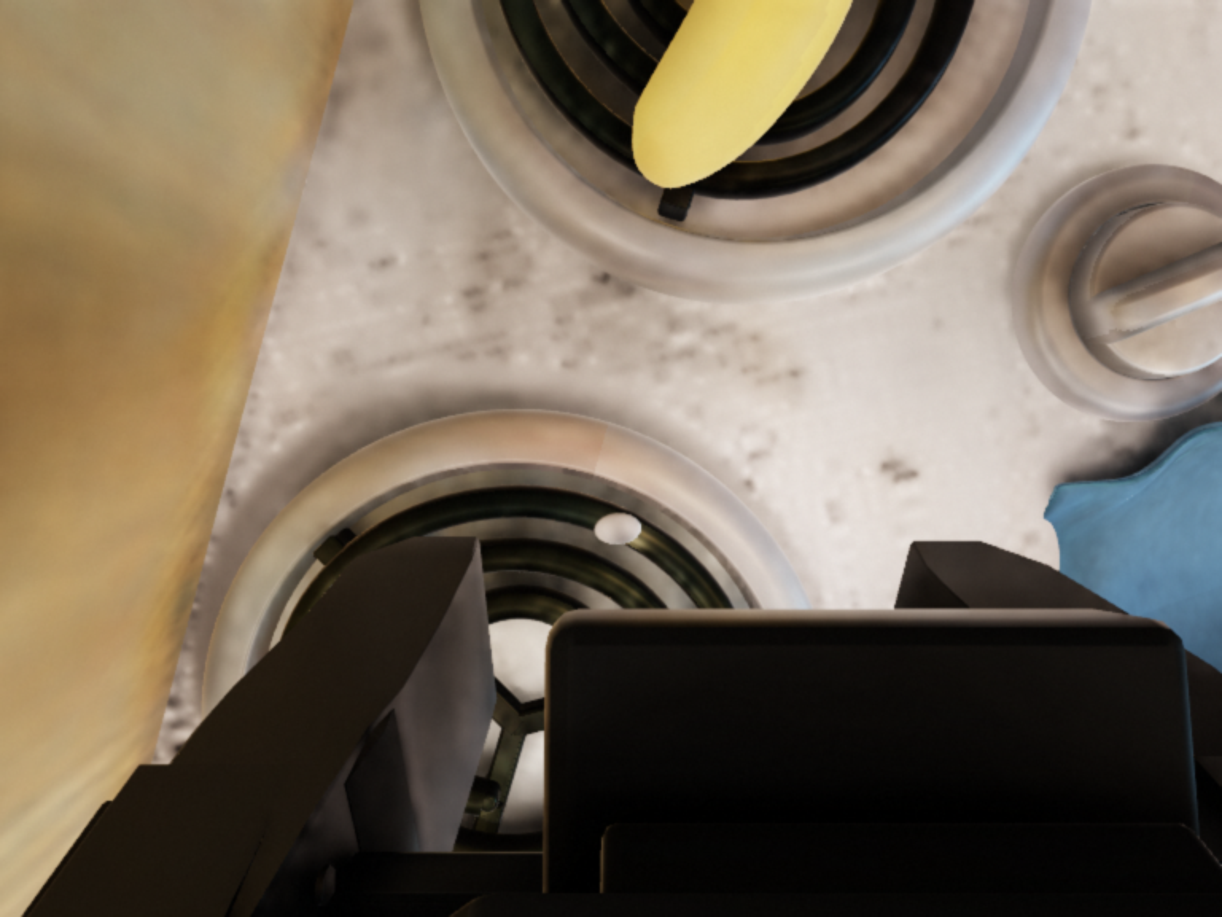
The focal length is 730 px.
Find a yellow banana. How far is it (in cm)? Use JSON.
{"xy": [737, 42], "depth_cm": 11.3}
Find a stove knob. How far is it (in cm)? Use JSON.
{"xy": [1167, 260], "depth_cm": 14.7}
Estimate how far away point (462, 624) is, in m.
0.074
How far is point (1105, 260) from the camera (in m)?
0.147
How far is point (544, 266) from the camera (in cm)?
15.7
